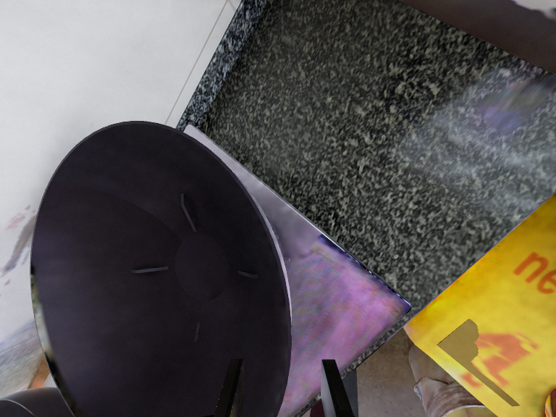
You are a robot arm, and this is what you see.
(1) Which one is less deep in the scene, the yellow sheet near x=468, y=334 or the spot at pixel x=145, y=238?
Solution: The spot at pixel x=145, y=238, it seems.
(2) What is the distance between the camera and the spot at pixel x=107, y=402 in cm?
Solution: Roughly 23.3 centimeters from the viewpoint.
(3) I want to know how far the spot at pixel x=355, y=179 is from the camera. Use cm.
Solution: Around 34.4 centimeters.
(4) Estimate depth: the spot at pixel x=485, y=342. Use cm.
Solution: Roughly 49.0 centimeters.
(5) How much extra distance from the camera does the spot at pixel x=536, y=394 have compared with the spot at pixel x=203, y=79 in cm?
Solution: 10.0 centimeters farther.
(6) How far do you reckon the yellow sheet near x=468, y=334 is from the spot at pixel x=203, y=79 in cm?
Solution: Looks like 79.1 centimeters.
